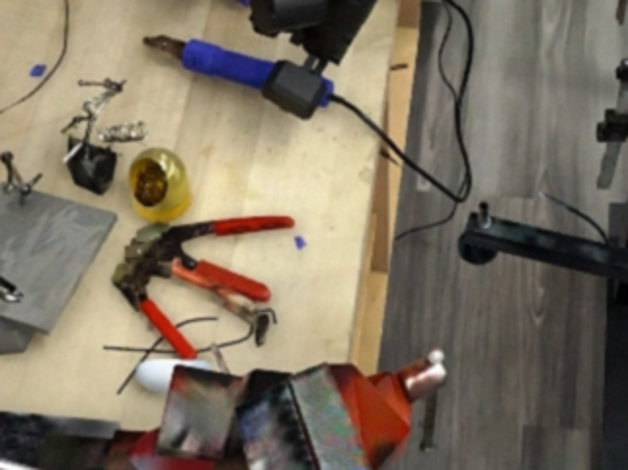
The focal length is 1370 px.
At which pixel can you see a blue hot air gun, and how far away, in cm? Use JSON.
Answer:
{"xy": [190, 53], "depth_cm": 159.2}

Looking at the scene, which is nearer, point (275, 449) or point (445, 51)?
point (275, 449)

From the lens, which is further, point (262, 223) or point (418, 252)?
point (418, 252)

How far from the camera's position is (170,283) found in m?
1.44

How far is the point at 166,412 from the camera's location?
1.19m

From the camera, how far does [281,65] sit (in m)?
1.45

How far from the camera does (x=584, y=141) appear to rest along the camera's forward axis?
2739 millimetres

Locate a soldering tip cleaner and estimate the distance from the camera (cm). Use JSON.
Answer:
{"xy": [168, 178], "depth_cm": 144.9}

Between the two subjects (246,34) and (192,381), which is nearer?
(192,381)

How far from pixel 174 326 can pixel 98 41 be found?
44.0 centimetres

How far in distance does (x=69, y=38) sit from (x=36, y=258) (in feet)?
1.18

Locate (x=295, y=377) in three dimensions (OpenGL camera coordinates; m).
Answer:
(-0.016, -0.122, -1.176)

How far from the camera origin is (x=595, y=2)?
297.1 cm

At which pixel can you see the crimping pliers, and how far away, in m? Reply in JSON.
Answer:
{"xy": [125, 275], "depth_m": 1.436}

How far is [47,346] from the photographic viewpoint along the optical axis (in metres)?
1.40

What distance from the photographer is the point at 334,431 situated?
1146 mm

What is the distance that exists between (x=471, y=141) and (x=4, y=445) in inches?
64.23

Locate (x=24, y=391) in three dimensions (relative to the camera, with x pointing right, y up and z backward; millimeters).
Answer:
(-290, -156, -1370)

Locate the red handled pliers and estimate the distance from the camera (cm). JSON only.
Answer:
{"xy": [250, 289], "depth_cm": 141.4}

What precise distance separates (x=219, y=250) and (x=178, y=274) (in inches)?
2.33

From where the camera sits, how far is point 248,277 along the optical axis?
4.723 ft
